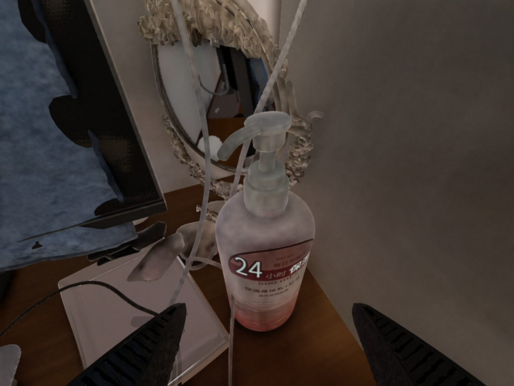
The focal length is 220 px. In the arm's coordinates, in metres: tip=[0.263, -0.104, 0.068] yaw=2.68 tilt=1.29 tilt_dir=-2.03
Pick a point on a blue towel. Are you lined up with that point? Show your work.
Blue towel: at (44, 167)
Where the gripper would land if lowered vertically: (262, 343)
Offset right in the picture ≈ -0.139 m
Offset up in the picture ≈ 0.056 m
Picture right, in the arm's axes = (cos(yaw), sin(yaw)) = (cos(2.68), sin(2.68)) = (-0.895, 0.445)
Picture up, in the arm's axes = (-sin(yaw), cos(yaw)) = (-0.445, -0.895)
Move = offset right * picture right + offset up * picture up = -0.139 * (-0.895, 0.445) + 0.056 * (-0.445, -0.895) = (0.099, -0.112) m
New position = tip + move = (0.263, -0.104) + (0.099, -0.112) = (0.362, -0.216) m
Distance to move = sqrt(0.099^2 + (-0.112)^2) = 0.149 m
Lined up (within 0.02 m)? 0.149 >= 0.02, so no
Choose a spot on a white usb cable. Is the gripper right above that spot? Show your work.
White usb cable: at (269, 85)
Where the gripper would land if lowered vertically: (262, 343)
Offset right in the picture ≈ 0.000 m
Offset up in the picture ≈ 0.069 m
Picture right, in the arm's axes = (cos(yaw), sin(yaw)) = (cos(2.68), sin(2.68)) = (-0.895, 0.445)
Picture up, in the arm's axes = (-sin(yaw), cos(yaw)) = (-0.445, -0.895)
Move = offset right * picture right + offset up * picture up = 0.000 * (-0.895, 0.445) + 0.069 * (-0.445, -0.895) = (-0.031, -0.062) m
New position = tip + move = (0.263, -0.104) + (-0.031, -0.062) = (0.232, -0.166) m
Distance to move = sqrt((-0.031)^2 + (-0.062)^2) = 0.069 m
Lined up (within 0.02 m)? 0.069 >= 0.02, so no
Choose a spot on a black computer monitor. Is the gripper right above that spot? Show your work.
Black computer monitor: at (85, 58)
Where the gripper would land if lowered vertically: (262, 343)
Offset right in the picture ≈ -0.099 m
Offset up in the picture ≈ 0.080 m
Picture right, in the arm's axes = (cos(yaw), sin(yaw)) = (cos(2.68), sin(2.68)) = (-0.895, 0.445)
Picture up, in the arm's axes = (-sin(yaw), cos(yaw)) = (-0.445, -0.895)
Move = offset right * picture right + offset up * picture up = -0.099 * (-0.895, 0.445) + 0.080 * (-0.445, -0.895) = (0.053, -0.116) m
New position = tip + move = (0.263, -0.104) + (0.053, -0.116) = (0.316, -0.220) m
Distance to move = sqrt(0.053^2 + (-0.116)^2) = 0.128 m
Lined up (within 0.02 m)? 0.128 >= 0.02, so no
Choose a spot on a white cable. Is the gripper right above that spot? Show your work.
White cable: at (175, 3)
Where the gripper would land if lowered vertically: (262, 343)
Offset right in the picture ≈ -0.048 m
Offset up in the picture ≈ 0.090 m
Picture right, in the arm's axes = (cos(yaw), sin(yaw)) = (cos(2.68), sin(2.68)) = (-0.895, 0.445)
Picture up, in the arm's axes = (-sin(yaw), cos(yaw)) = (-0.445, -0.895)
Move = offset right * picture right + offset up * picture up = -0.048 * (-0.895, 0.445) + 0.090 * (-0.445, -0.895) = (0.003, -0.102) m
New position = tip + move = (0.263, -0.104) + (0.003, -0.102) = (0.266, -0.206) m
Distance to move = sqrt(0.003^2 + (-0.102)^2) = 0.102 m
Lined up (within 0.02 m)? 0.102 >= 0.02, so no
